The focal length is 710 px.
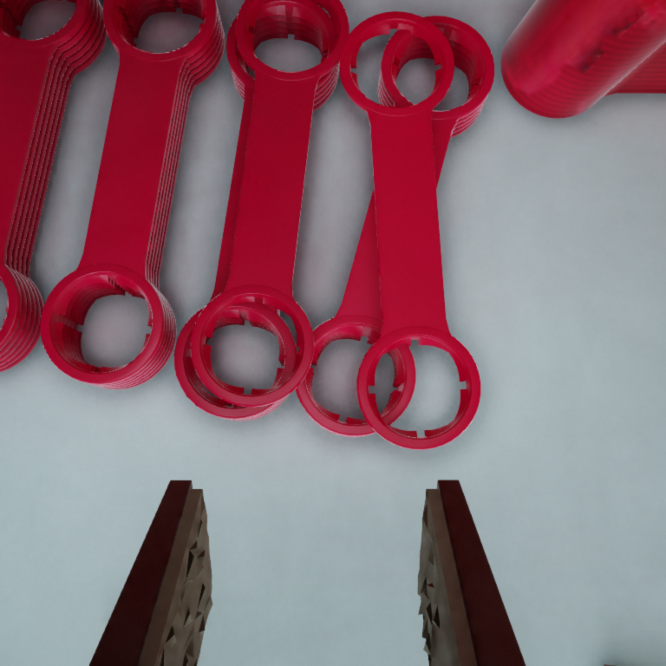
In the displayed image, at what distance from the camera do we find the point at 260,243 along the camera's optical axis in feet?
0.766

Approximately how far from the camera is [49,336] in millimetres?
228

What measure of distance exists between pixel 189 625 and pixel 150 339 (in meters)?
0.135

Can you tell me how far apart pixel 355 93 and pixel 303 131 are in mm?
22

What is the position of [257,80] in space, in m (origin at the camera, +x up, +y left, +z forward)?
(0.086, 0.026, 0.243)

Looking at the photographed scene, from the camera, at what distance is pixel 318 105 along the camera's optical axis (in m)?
0.261

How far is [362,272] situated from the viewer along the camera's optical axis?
235mm

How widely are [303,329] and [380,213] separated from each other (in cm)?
4.7

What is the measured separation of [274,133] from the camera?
0.240 metres

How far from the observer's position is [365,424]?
0.745 feet

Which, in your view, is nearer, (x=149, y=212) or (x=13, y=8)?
(x=149, y=212)

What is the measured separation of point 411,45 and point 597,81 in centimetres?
6.7

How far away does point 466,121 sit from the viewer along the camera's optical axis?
253 mm

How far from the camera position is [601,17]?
0.209 metres

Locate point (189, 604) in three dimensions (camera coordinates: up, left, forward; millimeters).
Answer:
(-40, 21, 105)

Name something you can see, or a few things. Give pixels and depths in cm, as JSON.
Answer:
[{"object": "flat red bar", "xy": [417, 225], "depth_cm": 23.5}]
